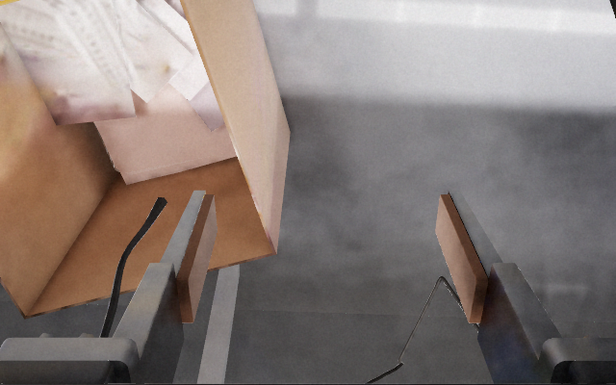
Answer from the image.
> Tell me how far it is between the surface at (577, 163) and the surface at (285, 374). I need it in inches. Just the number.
33.1
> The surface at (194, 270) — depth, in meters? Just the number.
0.153
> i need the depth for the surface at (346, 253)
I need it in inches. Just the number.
48.2
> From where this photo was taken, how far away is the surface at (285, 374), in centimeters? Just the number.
140.3
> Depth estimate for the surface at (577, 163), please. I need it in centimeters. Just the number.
112.4
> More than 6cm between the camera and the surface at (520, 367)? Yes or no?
Yes
